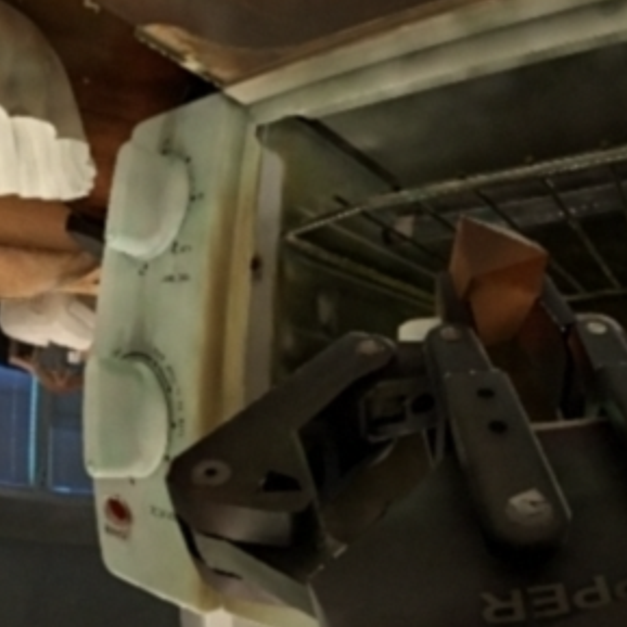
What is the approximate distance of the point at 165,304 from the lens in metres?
0.185

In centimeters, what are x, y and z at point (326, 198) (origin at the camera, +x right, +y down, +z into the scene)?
(0.5, -4.6, 22.0)

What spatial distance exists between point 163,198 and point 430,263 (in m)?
0.161

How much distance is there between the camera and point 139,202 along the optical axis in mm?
185

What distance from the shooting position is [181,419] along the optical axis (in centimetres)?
17.3

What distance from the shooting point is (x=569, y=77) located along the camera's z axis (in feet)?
0.533

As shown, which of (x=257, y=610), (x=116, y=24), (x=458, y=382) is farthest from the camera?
(x=116, y=24)

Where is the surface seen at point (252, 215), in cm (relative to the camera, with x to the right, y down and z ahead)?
(-2.0, -3.1, 18.1)

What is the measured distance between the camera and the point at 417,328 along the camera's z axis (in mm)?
136

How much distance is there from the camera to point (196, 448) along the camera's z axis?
90 mm

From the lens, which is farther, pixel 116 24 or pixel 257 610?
pixel 116 24

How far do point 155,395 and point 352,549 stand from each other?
115 millimetres

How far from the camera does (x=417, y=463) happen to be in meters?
0.260

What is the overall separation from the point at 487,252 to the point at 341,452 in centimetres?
6.1

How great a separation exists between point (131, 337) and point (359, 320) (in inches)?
3.60

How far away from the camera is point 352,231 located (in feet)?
0.772

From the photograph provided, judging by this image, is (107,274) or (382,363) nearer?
(382,363)
